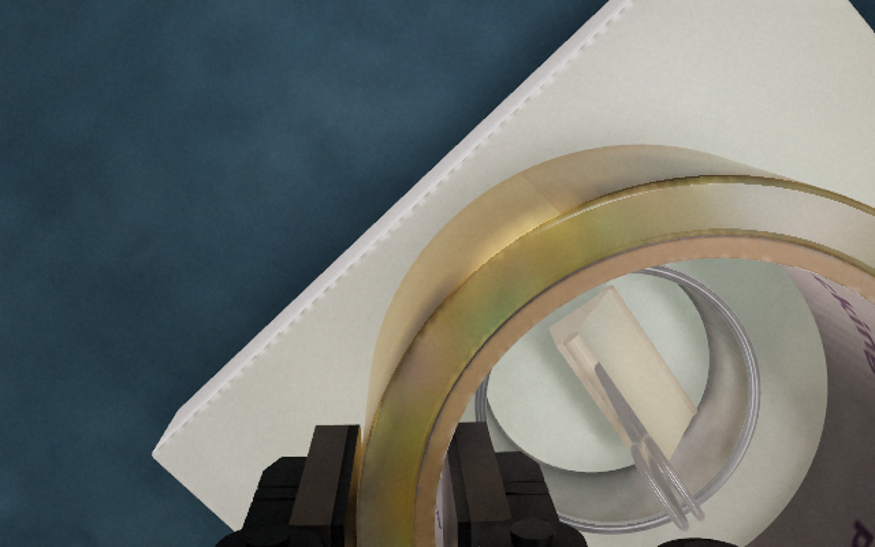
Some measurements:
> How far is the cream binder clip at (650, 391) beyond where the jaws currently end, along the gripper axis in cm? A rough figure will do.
4 centimetres
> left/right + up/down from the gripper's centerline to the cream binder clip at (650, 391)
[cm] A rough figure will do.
5 centimetres right and 0 centimetres up
